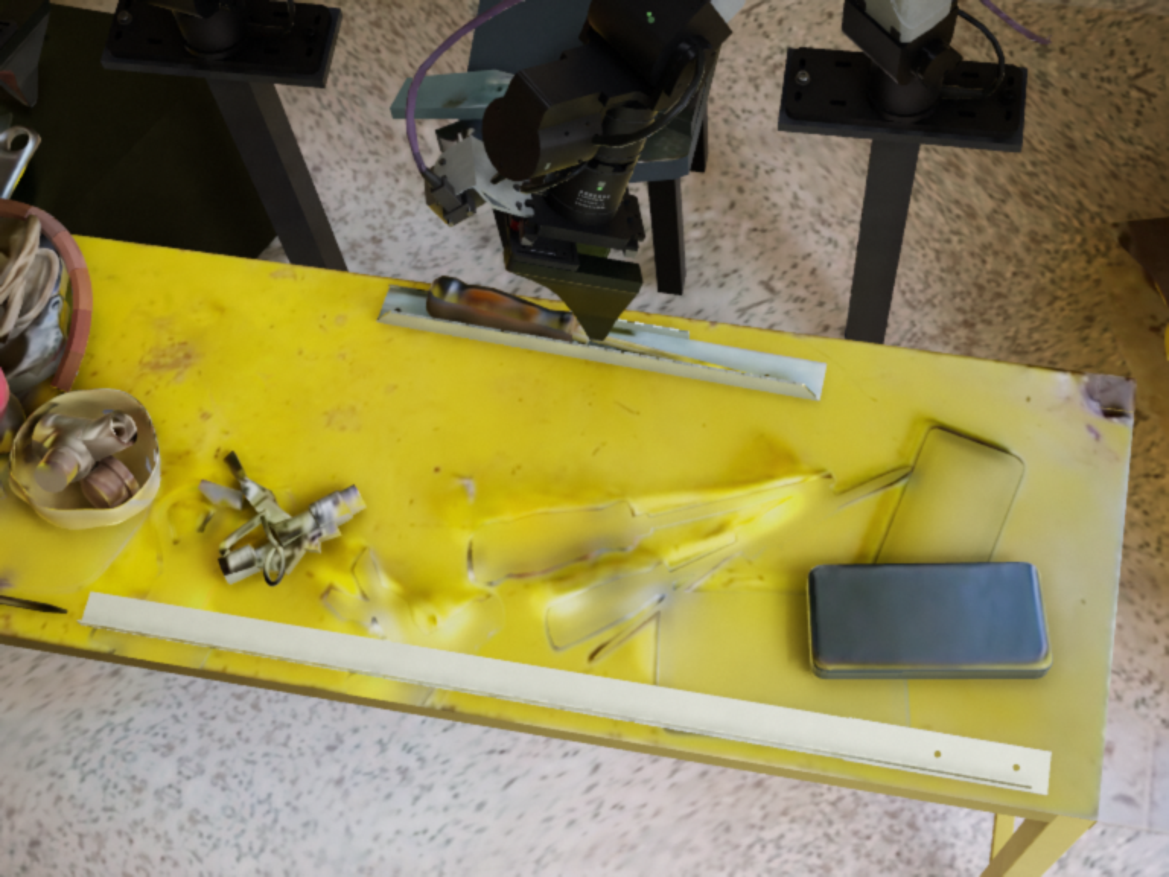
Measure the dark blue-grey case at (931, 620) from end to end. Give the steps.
Physical size ≈ 17.7 cm
Endpoints: (808, 620), (1046, 620)
Apparent size = 1046 − 808 = 238 px
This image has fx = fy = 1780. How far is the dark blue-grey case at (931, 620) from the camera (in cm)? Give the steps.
Distance from the camera = focal length × physical size / apparent size = 1780 × 17.7 / 238 = 132.4 cm
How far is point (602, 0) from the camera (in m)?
1.17
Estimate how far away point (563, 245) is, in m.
1.28
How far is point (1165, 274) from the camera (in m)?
1.83
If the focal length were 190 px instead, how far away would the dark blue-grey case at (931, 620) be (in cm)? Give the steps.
Distance from the camera = focal length × physical size / apparent size = 190 × 17.7 / 238 = 14.1 cm
